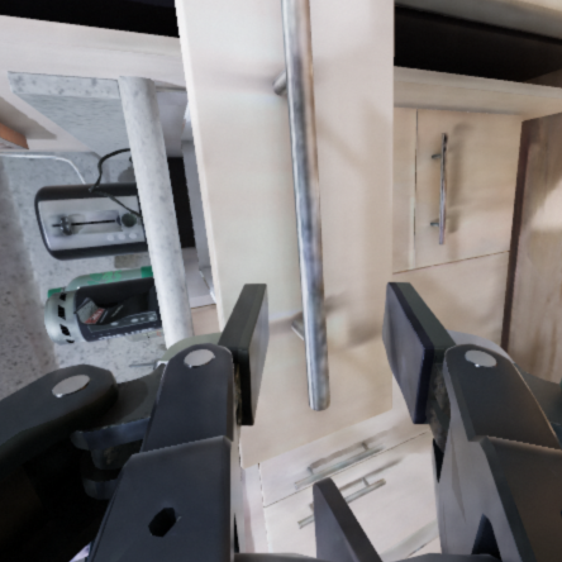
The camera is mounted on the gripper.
Input: How far above or below the gripper's pointing line does the point at [309, 410] sit in the in-hand camera? Use cm. Return JSON. Positive means down.
Output: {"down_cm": 10.7}
Input: Does the end effector have to travel left to line up with the point at [342, 295]? Return JSON.
Output: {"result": false}
Input: What vertical offset, in the gripper frame, lies between the point at [184, 38] and the gripper's approach axis? Use cm. Return JSON. Use signs: + is down.
Output: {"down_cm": -9.6}
Input: How far forward must the end effector still travel before its fingertips draw level with the point at [184, 38]? Use cm. Return JSON.
Output: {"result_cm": 7.0}
Input: L/R offset to the point at [184, 38] from the tips? Use cm. Return JSON. Use signs: + is left.
Output: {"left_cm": 6.0}
Input: Along the viewing direction, how far away is the point at [342, 295]? Use cm. Return JSON.
Output: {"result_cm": 19.6}
Input: In the approach direction, what's the distance between the fingertips and the point at [309, 410]? Use cm. Return JSON.
Output: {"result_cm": 6.5}
